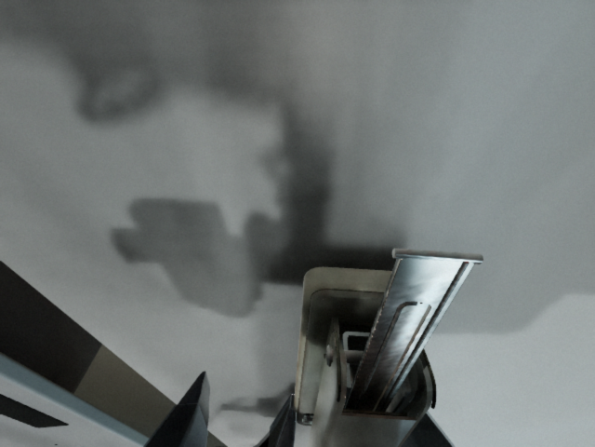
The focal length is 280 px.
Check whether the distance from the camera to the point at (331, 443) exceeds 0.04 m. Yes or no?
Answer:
yes
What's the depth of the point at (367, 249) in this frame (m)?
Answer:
0.091
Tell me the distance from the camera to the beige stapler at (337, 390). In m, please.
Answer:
0.063
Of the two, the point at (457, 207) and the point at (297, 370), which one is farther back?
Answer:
point at (297, 370)
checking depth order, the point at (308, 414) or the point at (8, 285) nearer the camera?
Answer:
point at (308, 414)
